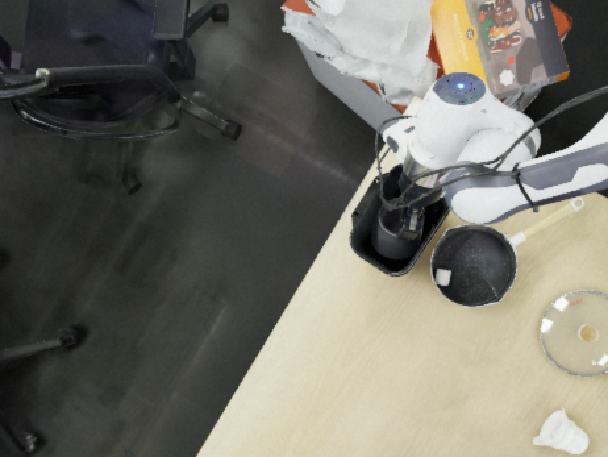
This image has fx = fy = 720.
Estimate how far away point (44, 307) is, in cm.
249.5
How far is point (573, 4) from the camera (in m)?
2.144
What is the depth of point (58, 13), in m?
2.043
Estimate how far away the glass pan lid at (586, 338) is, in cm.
140.7
